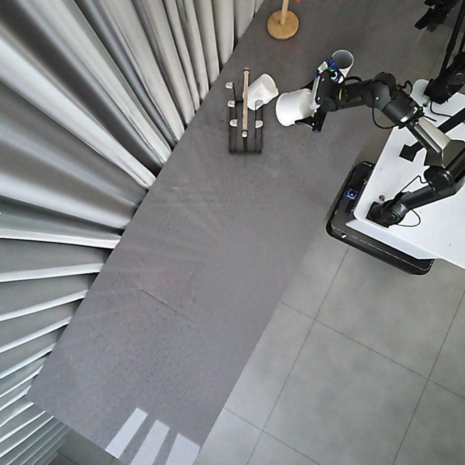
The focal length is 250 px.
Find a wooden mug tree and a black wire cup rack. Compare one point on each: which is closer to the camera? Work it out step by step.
Wooden mug tree: pixel (289, 24), depth: about 104.9 cm
Black wire cup rack: pixel (245, 92), depth: about 84.3 cm
Compare the depths: 84.3 < 104.9
Answer: black wire cup rack
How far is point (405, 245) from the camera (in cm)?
143.8
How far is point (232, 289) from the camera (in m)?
0.938
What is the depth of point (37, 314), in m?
0.850
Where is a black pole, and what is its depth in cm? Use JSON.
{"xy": [458, 27], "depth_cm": 120.5}
